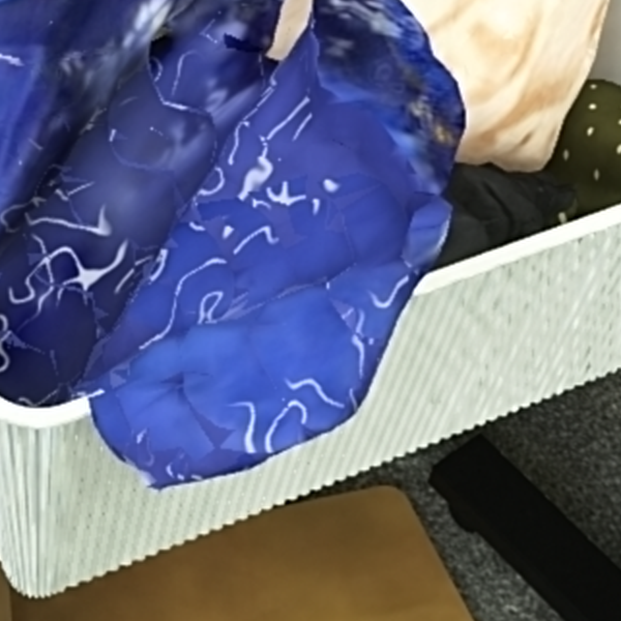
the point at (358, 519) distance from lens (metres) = 1.494
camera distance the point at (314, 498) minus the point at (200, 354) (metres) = 0.994
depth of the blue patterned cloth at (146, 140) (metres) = 0.626
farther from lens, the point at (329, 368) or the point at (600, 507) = point at (600, 507)
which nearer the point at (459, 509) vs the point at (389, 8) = point at (389, 8)
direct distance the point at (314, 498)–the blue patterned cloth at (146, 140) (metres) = 0.934
